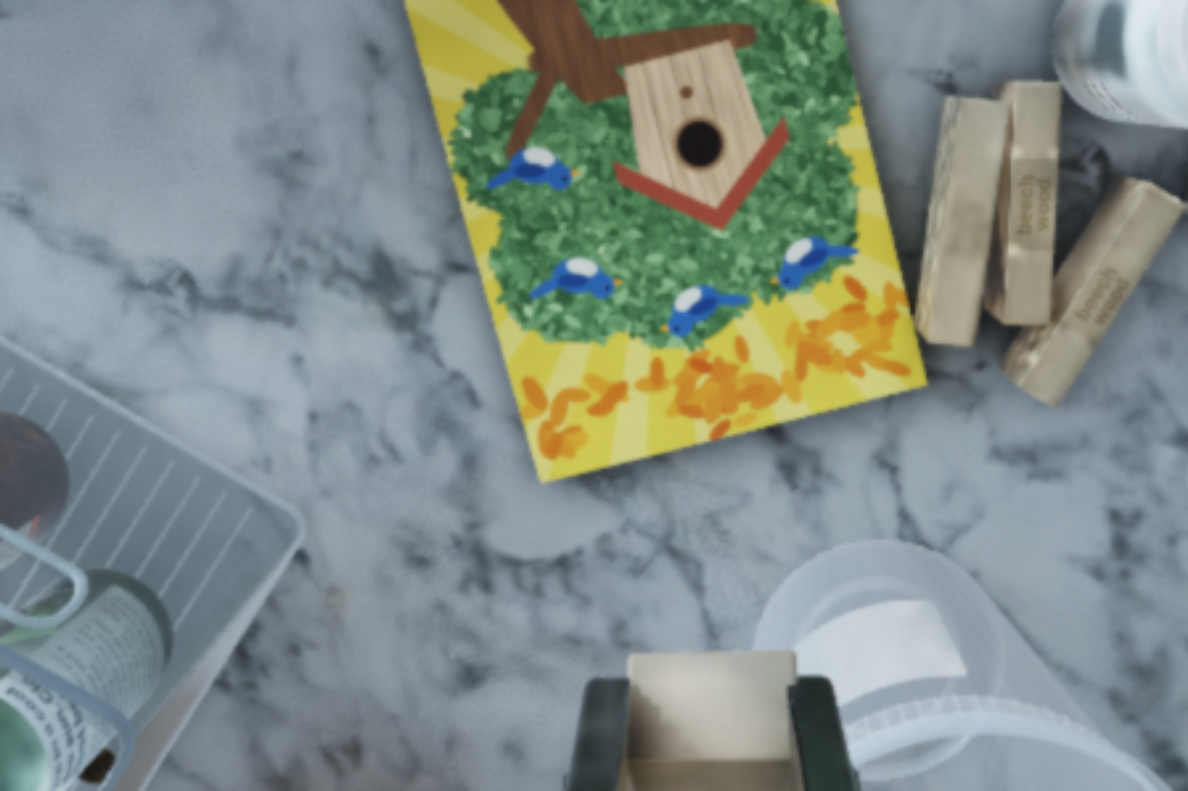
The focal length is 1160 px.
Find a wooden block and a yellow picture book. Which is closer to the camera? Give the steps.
Wooden block: at (697, 779), depth ≈ 16.4 cm
Yellow picture book: at (702, 191), depth ≈ 36.5 cm
Depths: 16.4 < 36.5
Answer: wooden block
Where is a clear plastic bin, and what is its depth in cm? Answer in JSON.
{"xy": [14, 419], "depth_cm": 34.1}
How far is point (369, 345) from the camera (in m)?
0.379
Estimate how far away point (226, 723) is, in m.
0.395
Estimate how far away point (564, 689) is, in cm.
39.5
